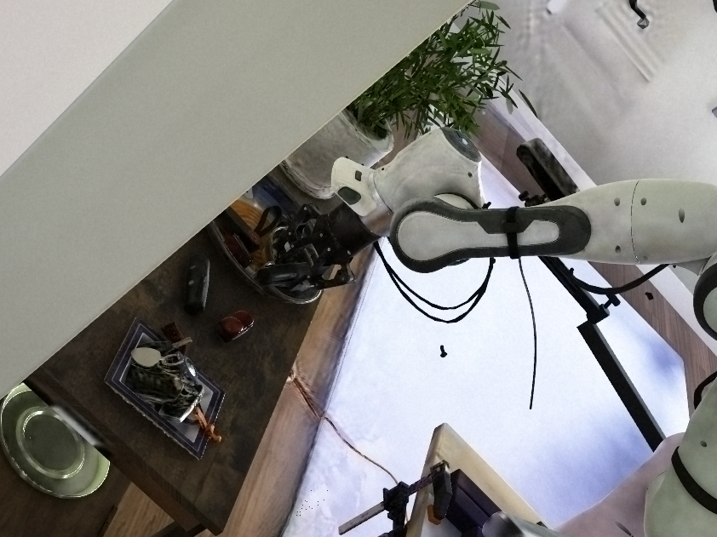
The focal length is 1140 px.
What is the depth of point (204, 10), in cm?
75.5
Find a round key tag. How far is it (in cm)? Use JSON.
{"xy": [138, 355], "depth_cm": 147.8}
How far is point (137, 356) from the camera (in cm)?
147.6
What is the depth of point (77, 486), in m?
1.781
